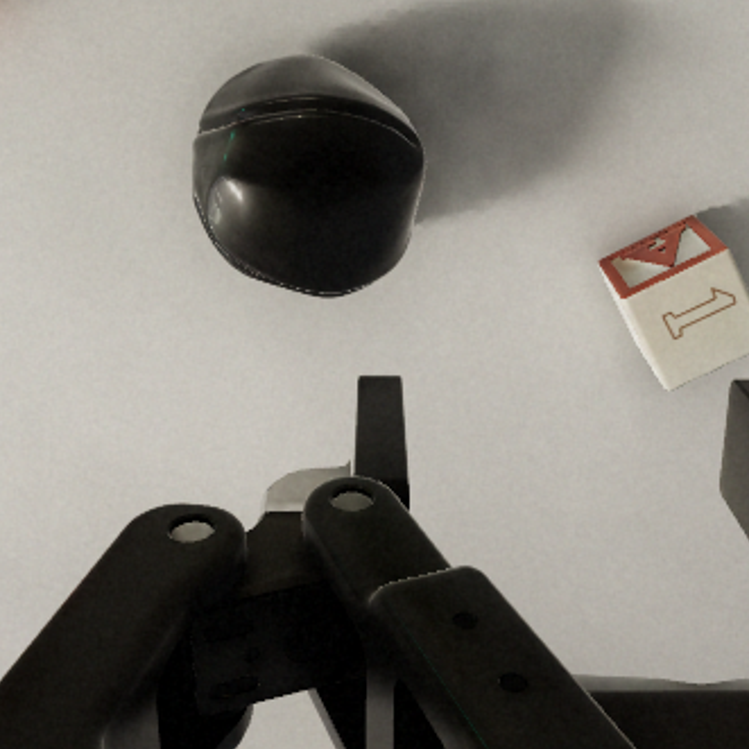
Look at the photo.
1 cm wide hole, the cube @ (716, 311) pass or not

no

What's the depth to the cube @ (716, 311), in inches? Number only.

10.3

